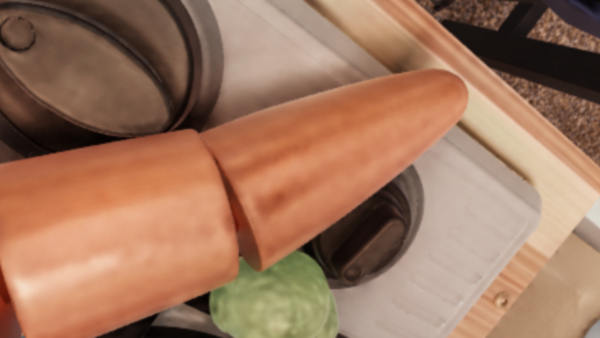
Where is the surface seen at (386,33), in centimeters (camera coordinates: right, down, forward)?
(2.5, -3.9, 14.9)

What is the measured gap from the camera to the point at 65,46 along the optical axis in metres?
0.097

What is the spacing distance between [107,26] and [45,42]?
0.015 meters

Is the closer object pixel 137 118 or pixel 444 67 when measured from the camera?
pixel 137 118

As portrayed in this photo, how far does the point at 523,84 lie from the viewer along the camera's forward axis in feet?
2.622

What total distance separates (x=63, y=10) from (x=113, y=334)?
0.244 ft

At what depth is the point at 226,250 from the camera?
0.099 meters

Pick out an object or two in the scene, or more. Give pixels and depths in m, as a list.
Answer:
- knob [44,38]: 0.095 m
- large orange carrot [130,239]: 0.090 m

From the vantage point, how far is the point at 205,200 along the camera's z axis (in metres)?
0.096

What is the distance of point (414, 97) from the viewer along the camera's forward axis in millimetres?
121

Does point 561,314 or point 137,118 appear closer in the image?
point 137,118

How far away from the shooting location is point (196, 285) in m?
0.100

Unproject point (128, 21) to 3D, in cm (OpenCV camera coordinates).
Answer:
(-3.6, -3.1, 10.7)

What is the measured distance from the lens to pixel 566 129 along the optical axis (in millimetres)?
852

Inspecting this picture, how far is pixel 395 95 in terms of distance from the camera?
12.0 cm

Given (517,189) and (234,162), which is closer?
(234,162)

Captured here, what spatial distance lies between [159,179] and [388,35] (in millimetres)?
85

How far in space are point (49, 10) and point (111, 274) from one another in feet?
0.163
